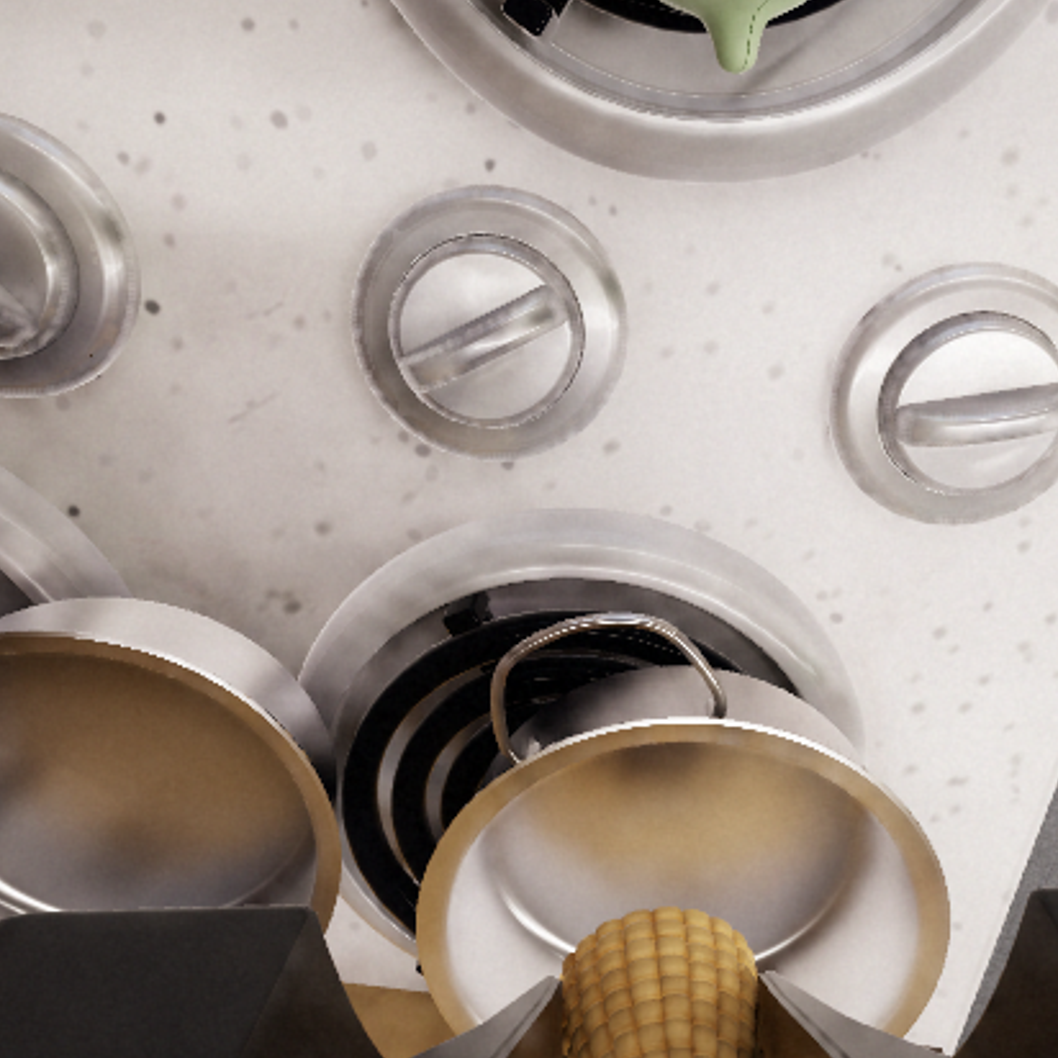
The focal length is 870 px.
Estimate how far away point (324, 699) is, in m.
0.183
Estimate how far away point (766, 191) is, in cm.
15.8
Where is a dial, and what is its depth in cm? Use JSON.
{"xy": [1000, 417], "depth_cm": 15.1}
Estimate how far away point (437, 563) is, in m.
0.174
